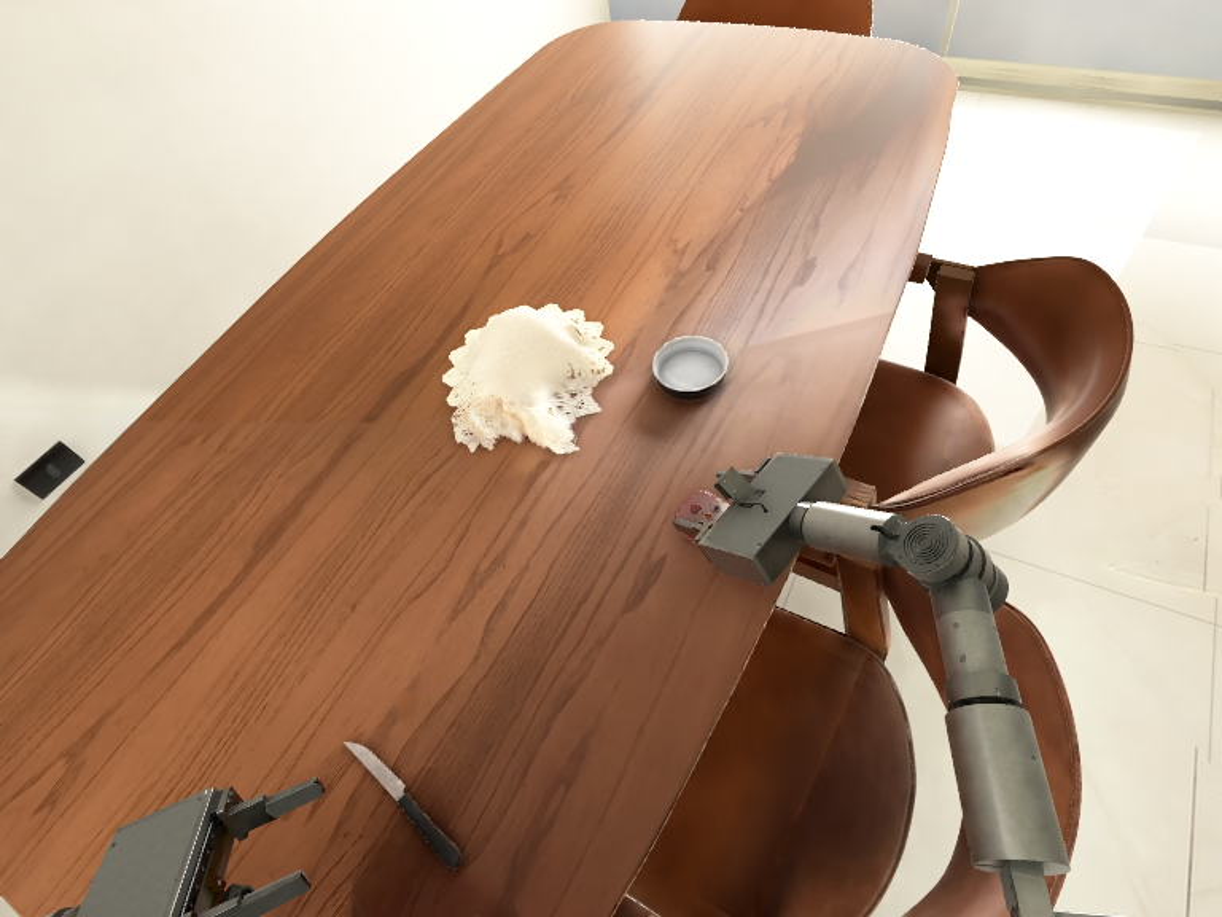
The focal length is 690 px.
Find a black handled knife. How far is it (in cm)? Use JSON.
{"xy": [438, 839], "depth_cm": 70.3}
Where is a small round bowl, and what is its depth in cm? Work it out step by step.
Pixel: (694, 379)
Opposite edges: (652, 368), (727, 368)
Apparent size = 727 − 652 = 75 px
Real size ≈ 11.2 cm
Depth = focal length × real size ÷ apparent size = 690 × 11.2 ÷ 75 = 103.0 cm
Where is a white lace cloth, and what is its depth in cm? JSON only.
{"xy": [549, 363], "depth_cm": 102.2}
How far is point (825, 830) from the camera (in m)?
0.90
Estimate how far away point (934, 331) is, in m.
1.26
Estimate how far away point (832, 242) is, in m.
1.16
